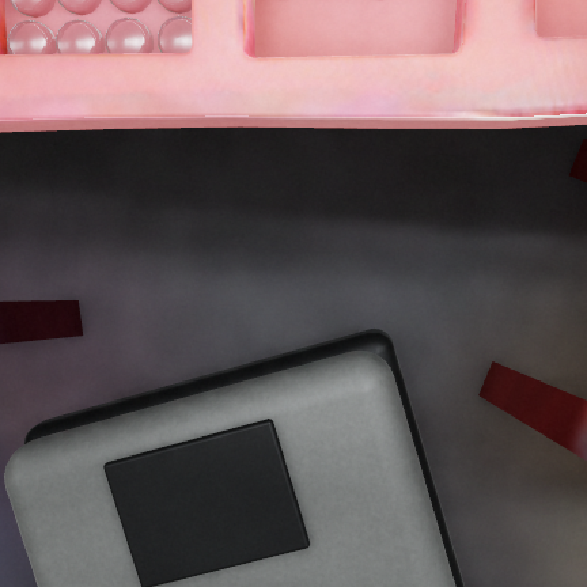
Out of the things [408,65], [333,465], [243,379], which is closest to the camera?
[408,65]

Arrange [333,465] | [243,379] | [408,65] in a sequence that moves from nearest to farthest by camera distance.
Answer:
1. [408,65]
2. [333,465]
3. [243,379]

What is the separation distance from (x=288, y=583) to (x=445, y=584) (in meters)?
0.174

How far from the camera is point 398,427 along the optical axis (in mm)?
818

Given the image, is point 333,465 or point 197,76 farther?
point 333,465

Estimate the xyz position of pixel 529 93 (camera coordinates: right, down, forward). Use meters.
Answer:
(0.064, -0.054, 0.196)

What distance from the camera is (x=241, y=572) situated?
843 mm

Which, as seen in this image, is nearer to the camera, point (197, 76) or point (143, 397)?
point (197, 76)

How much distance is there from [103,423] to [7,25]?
0.700 meters

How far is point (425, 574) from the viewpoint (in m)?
0.821

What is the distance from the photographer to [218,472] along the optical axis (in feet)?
2.709

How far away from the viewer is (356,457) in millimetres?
812

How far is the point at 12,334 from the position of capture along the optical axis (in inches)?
35.18

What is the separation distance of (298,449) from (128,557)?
0.768ft

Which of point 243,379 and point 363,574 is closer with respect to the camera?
point 363,574

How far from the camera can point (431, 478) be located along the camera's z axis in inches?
35.80

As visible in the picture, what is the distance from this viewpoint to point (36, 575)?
88.6cm

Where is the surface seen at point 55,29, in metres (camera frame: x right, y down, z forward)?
(-0.074, -0.083, 0.232)

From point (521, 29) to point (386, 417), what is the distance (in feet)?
2.132

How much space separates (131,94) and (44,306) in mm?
799

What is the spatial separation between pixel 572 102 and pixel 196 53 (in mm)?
104

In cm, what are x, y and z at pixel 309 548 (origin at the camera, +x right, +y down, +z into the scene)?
(1.8, 28.1, 83.0)

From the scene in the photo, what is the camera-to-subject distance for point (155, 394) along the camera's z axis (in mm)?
937
